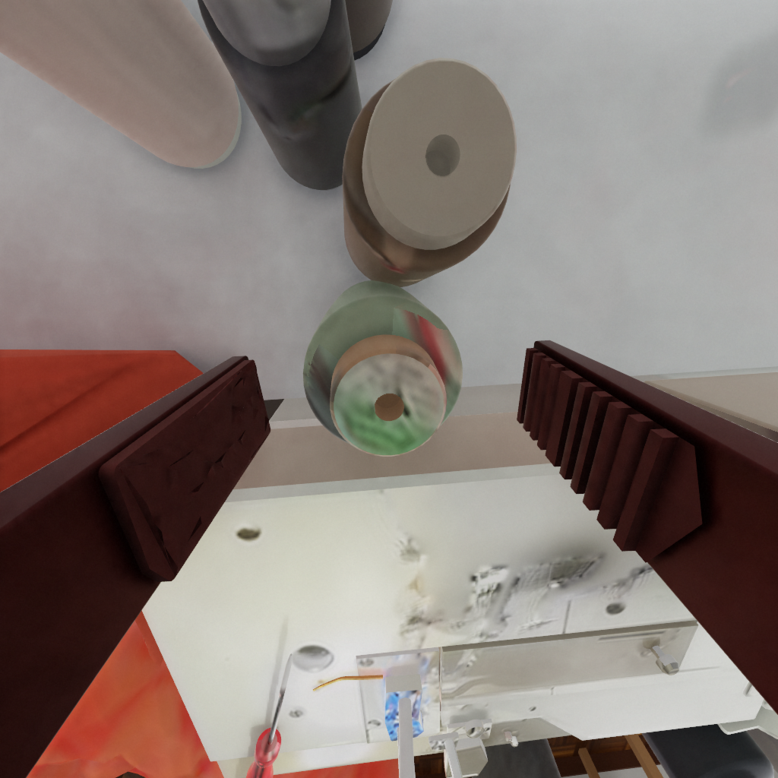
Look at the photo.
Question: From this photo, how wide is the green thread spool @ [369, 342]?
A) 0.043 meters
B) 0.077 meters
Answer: A

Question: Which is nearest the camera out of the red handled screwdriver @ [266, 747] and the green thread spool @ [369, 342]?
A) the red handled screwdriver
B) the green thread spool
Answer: B

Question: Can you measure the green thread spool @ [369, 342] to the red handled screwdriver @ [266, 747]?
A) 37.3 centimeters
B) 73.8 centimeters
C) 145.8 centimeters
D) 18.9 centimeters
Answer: D

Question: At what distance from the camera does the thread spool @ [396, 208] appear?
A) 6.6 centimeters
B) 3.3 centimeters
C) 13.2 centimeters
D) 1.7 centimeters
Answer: A

